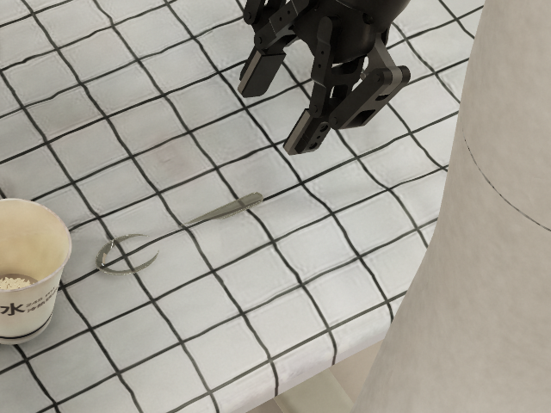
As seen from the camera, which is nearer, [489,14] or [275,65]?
[489,14]

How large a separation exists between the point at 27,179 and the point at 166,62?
147 millimetres

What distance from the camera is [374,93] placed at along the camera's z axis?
1.038m

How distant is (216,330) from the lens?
3.672ft

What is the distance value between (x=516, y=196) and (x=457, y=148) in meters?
0.041

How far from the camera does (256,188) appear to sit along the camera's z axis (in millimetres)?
1192

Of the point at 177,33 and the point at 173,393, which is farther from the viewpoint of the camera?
the point at 177,33

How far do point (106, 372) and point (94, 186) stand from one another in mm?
152

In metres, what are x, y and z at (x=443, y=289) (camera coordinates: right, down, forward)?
(0.060, 0.030, 0.596)

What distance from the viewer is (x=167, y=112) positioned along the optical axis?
122.1 cm

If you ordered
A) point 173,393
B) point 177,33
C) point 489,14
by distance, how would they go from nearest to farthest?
point 489,14 → point 173,393 → point 177,33

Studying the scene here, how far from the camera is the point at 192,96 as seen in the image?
1.232 metres

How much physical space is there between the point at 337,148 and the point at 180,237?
0.144 m

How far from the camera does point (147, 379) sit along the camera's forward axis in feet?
3.589

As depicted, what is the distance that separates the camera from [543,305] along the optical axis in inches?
21.73

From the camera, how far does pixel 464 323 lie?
1.929ft

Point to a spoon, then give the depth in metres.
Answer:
[234,209], 1.174 metres

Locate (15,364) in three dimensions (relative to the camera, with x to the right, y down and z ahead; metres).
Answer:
(-0.170, 0.103, 1.089)
